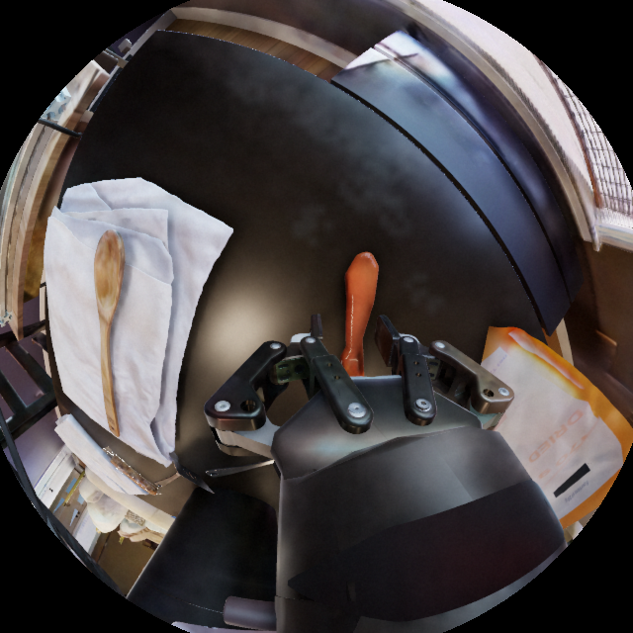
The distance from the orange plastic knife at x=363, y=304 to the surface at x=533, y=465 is 0.21 m.
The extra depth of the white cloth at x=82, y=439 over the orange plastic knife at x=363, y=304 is 0.10 m.
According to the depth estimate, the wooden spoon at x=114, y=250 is 0.14 m from the camera.
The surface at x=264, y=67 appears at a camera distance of 0.10 m.
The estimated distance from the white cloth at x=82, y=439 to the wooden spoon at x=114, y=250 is 0.48 m.
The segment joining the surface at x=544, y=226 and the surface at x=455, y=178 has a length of 0.35 m.
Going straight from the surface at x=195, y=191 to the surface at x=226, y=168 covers 0.03 m.
